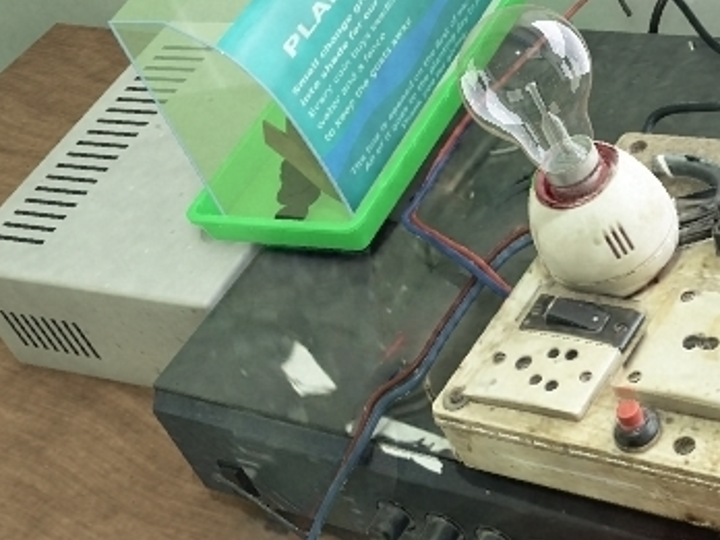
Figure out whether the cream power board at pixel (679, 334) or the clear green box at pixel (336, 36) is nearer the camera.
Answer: cream power board
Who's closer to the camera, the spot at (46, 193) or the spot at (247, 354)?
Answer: spot at (247, 354)
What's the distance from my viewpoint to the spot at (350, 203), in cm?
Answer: 90.9
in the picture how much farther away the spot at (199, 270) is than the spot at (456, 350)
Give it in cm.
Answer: 14.4
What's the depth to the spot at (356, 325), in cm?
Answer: 86.6
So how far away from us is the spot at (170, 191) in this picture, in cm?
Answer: 104.1
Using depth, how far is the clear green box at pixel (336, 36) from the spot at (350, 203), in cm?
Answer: 9.6
